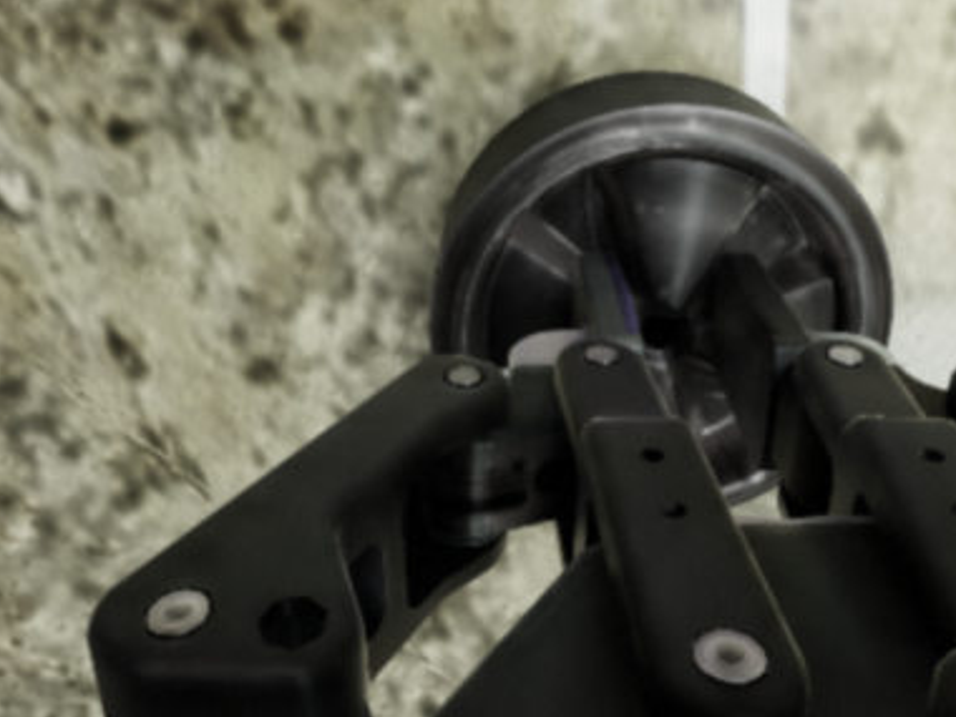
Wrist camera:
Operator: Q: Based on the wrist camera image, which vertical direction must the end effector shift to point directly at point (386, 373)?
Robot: down
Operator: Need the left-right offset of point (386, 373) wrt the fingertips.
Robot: left 5.4 centimeters
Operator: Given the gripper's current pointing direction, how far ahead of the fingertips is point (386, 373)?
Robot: ~2.9 centimeters
